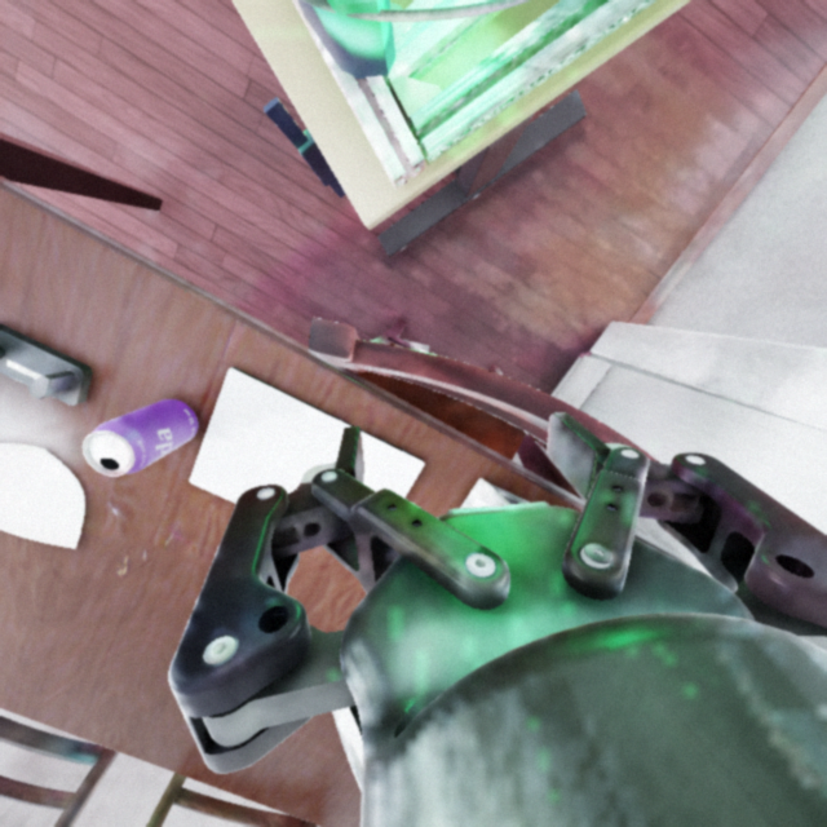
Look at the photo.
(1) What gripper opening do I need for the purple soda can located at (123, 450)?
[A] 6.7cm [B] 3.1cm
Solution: A
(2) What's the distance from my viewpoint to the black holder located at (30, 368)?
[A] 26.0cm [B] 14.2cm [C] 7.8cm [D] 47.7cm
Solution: D
